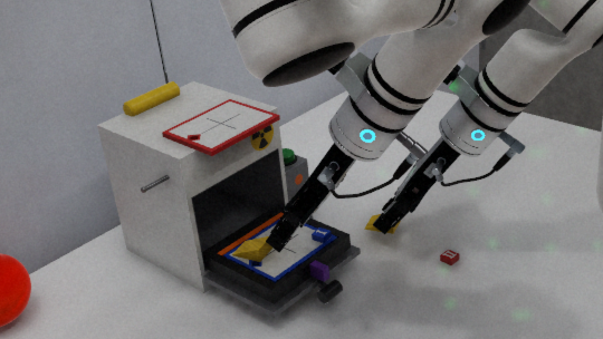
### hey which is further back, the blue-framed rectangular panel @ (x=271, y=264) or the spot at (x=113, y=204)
the spot at (x=113, y=204)

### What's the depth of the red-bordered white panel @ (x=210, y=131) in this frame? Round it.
about 34 inches

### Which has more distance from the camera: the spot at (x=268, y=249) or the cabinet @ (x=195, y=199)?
the cabinet @ (x=195, y=199)

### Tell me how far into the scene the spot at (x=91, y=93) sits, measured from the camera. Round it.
about 39 inches

